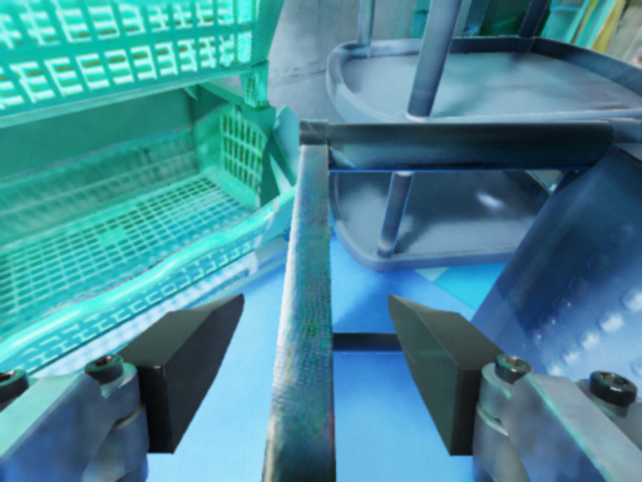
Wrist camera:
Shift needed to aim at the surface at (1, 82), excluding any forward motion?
left by 21.1 centimeters / up by 11.5 centimeters

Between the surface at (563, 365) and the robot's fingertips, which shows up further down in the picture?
the surface at (563, 365)

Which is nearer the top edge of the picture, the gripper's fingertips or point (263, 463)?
the gripper's fingertips

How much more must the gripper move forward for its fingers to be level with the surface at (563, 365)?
8.9 centimeters

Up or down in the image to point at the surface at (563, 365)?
down

